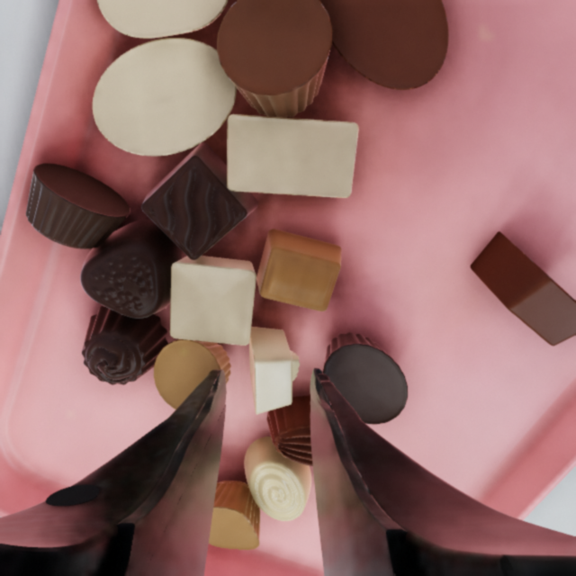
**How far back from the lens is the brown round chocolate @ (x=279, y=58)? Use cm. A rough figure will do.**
The camera is 11 cm from the brown round chocolate @ (x=279, y=58).

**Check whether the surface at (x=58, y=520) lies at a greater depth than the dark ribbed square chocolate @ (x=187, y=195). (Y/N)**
N

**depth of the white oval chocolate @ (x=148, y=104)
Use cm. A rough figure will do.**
Approximately 12 cm.

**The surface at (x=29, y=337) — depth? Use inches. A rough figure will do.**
It's 6 in away.

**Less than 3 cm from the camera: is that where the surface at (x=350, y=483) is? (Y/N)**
N

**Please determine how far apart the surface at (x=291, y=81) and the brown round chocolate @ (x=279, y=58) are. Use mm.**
About 7 mm, straight-line.

